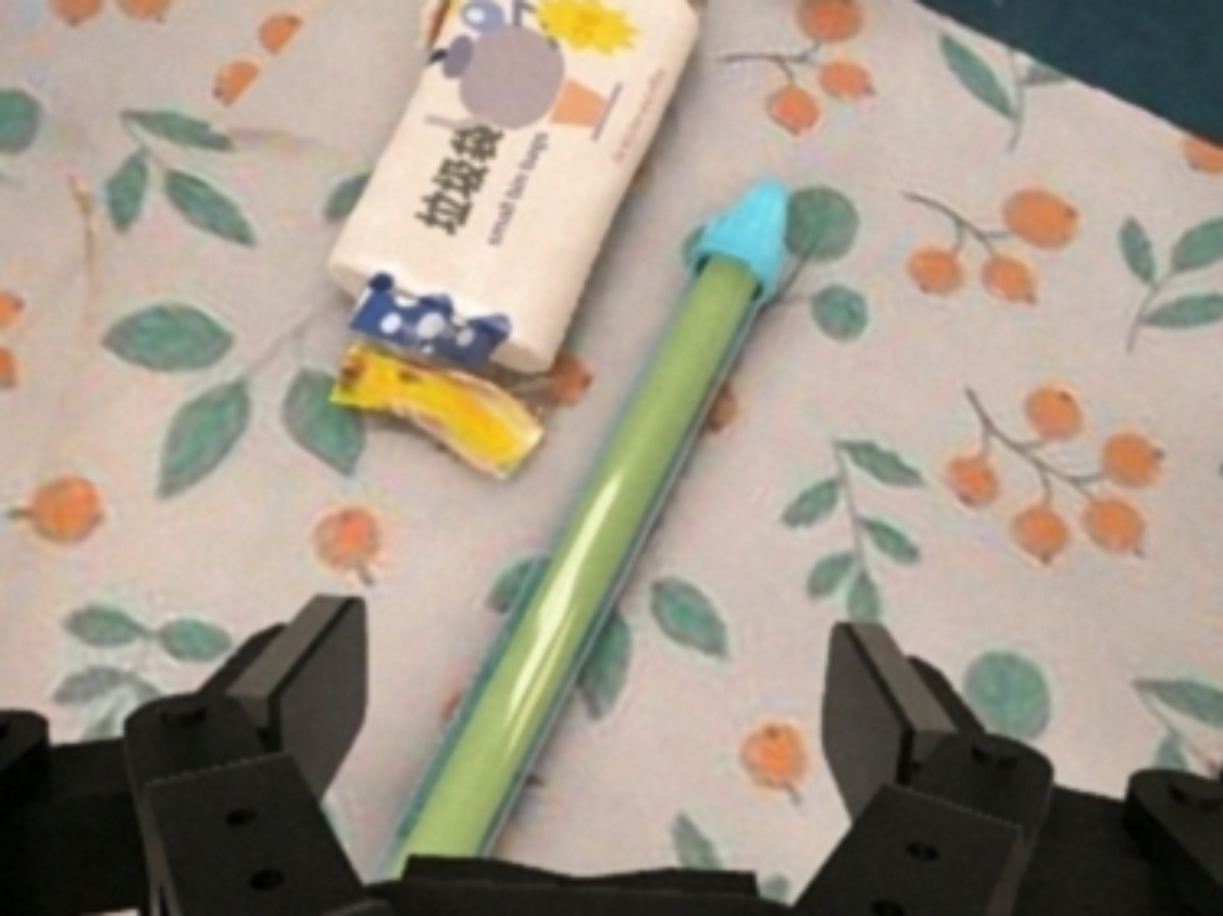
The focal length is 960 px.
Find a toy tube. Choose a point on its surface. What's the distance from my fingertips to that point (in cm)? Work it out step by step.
Where the fingertips would meet: pixel (597, 663), depth ~ 15.2 cm
Toy tube: pixel (536, 679), depth ~ 29.5 cm
Ahead = object depth - fingertip depth = 29.5 - 15.2 = 14.3 cm
Right of the fingertips ~ -2.1 cm
Down from the fingertips ~ 3.1 cm
Straight-line distance = sqrt(ahead**2 + right**2 + down**2) = sqrt(14.3**2 + (-2.1)**2 + 3.1**2) = 14.8 cm
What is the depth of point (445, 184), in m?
0.345
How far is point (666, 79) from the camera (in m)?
0.369
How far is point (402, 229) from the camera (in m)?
0.338
